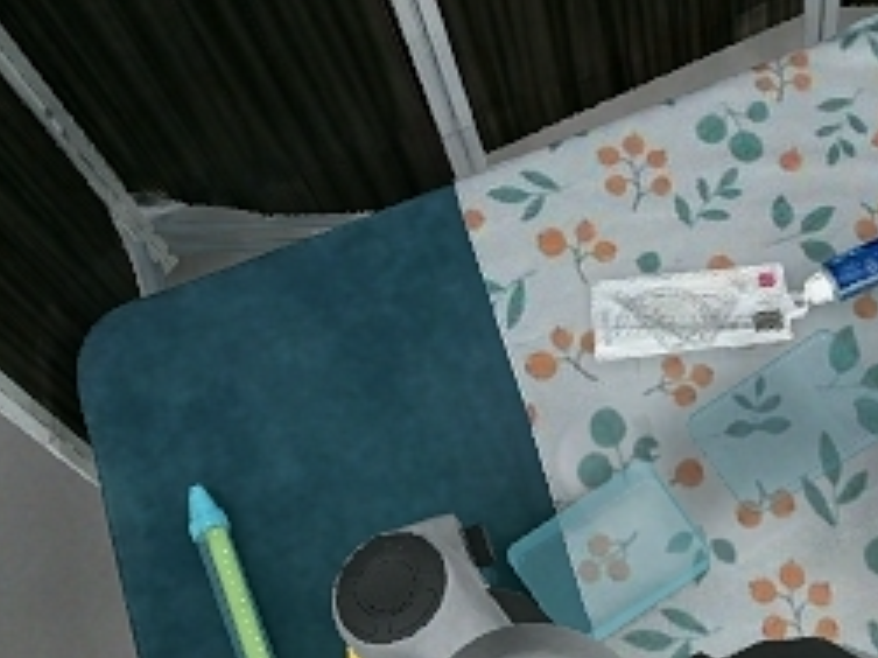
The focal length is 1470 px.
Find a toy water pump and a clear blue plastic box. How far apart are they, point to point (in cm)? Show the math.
Toy water pump: pixel (208, 516), depth ≈ 124.9 cm
Clear blue plastic box: pixel (589, 572), depth ≈ 123.5 cm
Difference across the image ≈ 32.8 cm
Depth difference = 124.9 − 123.5 = 1.4 cm
Straight-line distance = √(difference across the image² + depth difference²) = √(32.8² + 1.4²) = 32.8 cm
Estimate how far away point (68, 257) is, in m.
1.684
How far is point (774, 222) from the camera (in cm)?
136.8
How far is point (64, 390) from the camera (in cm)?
148.3
